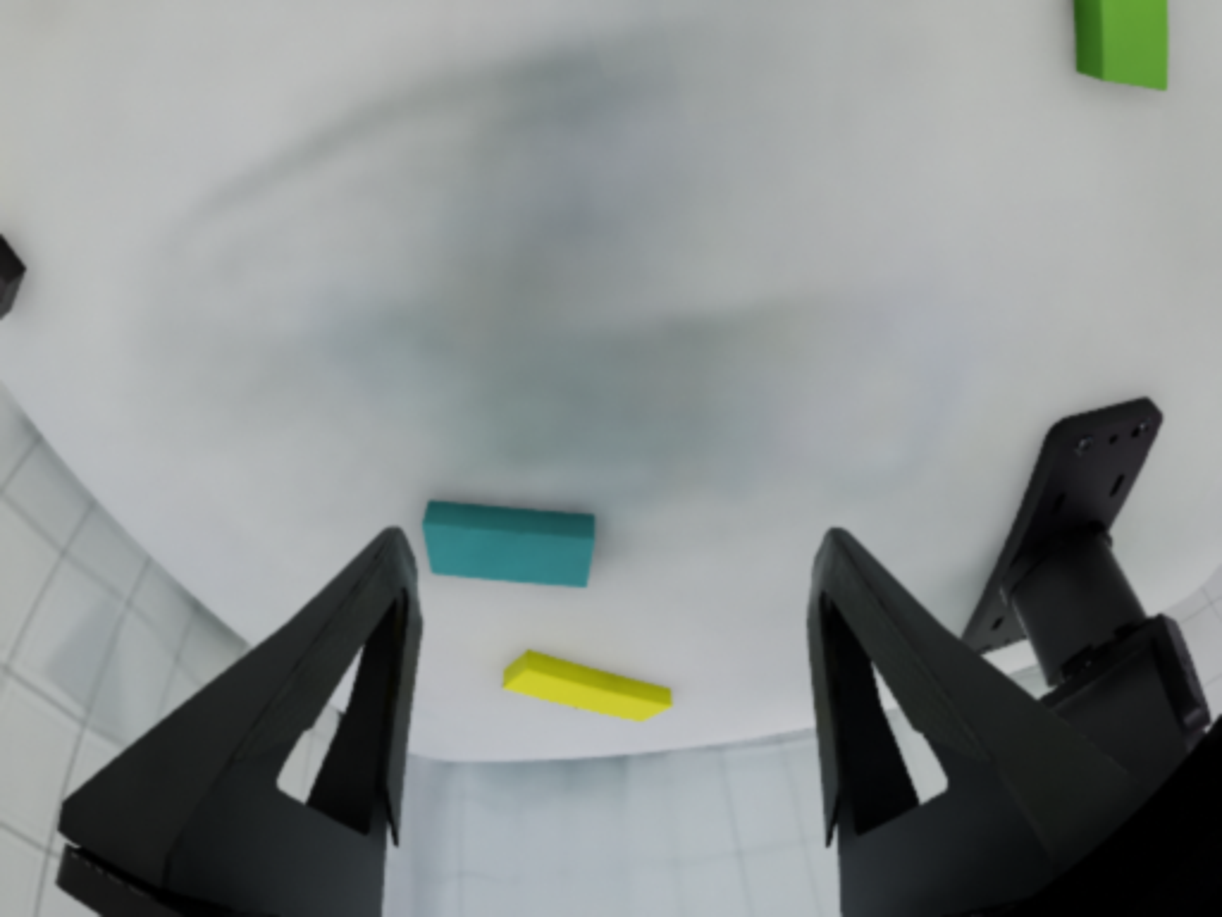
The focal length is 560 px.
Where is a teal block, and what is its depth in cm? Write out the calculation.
Pixel: (559, 555)
Edges: (425, 536), (591, 551)
Apparent size = sqrt((591 - 425)**2 + (551 - 536)**2) = 167 px
Real size ~ 6.1 cm
Distance = focal length * real size / apparent size = 560 * 6.1 / 167 = 20.5 cm
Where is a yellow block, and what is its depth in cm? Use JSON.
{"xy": [533, 679], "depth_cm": 27.7}
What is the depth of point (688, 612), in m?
0.255
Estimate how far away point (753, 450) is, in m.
0.185
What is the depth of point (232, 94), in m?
0.099
